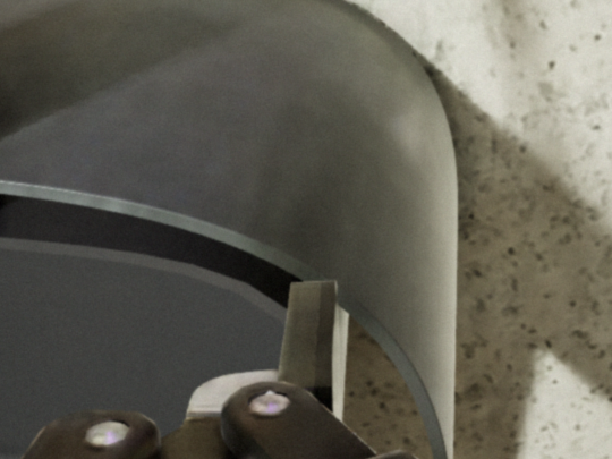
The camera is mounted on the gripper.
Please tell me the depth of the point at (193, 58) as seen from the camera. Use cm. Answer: ~26.3 centimeters
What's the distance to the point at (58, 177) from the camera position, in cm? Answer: ~21.0 centimeters
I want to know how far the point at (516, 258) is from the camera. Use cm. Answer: ~37.0 centimeters
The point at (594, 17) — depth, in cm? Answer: ~32.0 centimeters
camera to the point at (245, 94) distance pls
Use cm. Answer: ~25.3 centimeters
